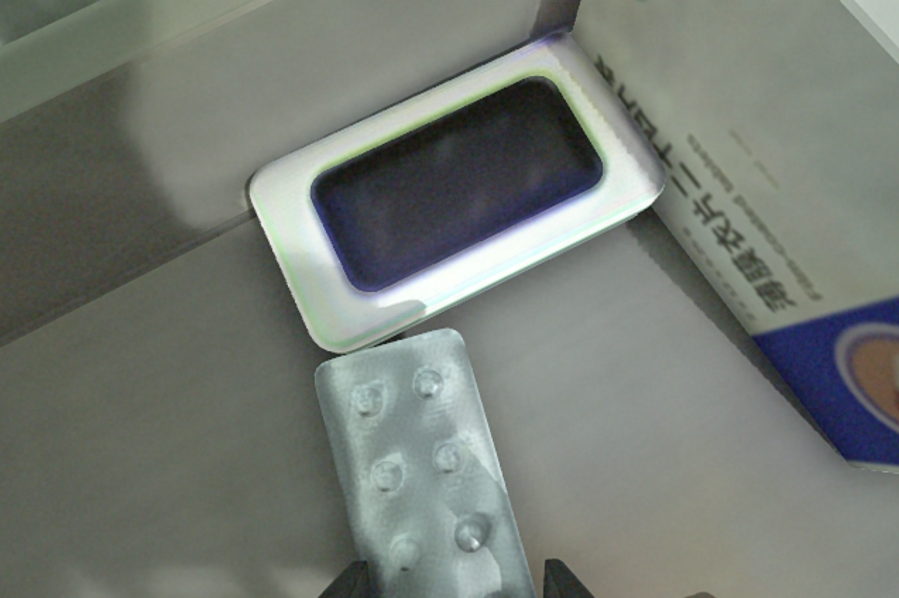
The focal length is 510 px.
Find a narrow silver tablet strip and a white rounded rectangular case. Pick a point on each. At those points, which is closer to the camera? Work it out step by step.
Narrow silver tablet strip: pixel (443, 492), depth ≈ 10.4 cm
White rounded rectangular case: pixel (542, 113), depth ≈ 13.1 cm
Depths: 10.4 < 13.1
Closer to the camera: narrow silver tablet strip
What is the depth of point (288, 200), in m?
0.13
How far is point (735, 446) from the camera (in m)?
0.13
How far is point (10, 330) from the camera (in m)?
0.14
